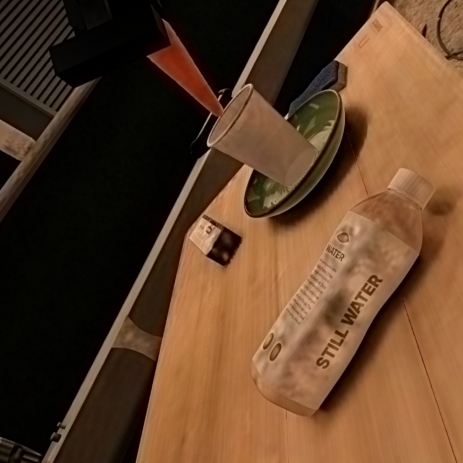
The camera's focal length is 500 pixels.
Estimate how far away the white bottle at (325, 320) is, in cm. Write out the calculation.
Actual span ≈ 18.9 cm
Opposite edges: (272, 402), (407, 197)
Span in pixels = sqrt((407 - 272)^2 + (402 - 197)^2) = 245 px
Depth = focal length * actual span / span in pixels = 500 * 18.9 / 245 = 38.6 cm
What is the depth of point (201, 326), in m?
0.70
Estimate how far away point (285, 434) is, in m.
0.42
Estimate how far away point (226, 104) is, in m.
1.41
